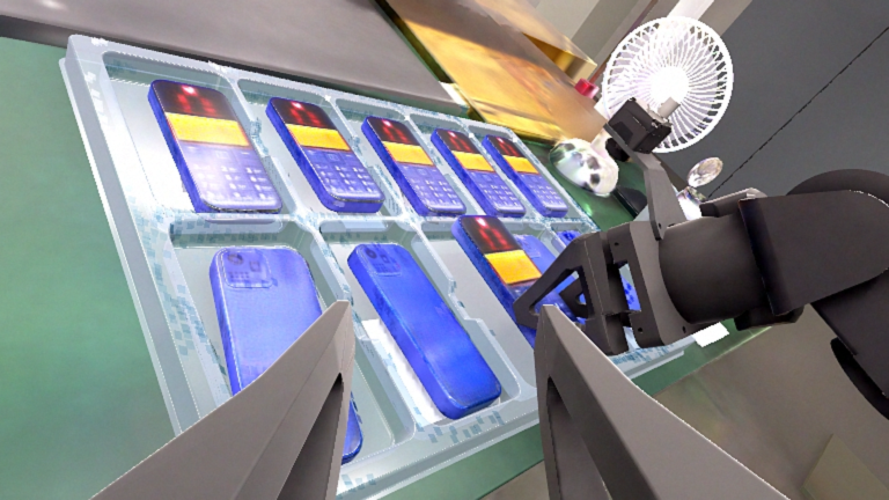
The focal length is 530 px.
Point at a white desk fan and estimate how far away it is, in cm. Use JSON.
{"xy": [668, 74], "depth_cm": 64.4}
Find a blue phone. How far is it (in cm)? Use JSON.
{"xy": [322, 161], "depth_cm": 39.8}
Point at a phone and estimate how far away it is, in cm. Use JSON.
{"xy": [515, 269], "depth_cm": 38.2}
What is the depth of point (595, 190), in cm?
73.5
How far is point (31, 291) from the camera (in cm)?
23.6
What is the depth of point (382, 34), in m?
0.691
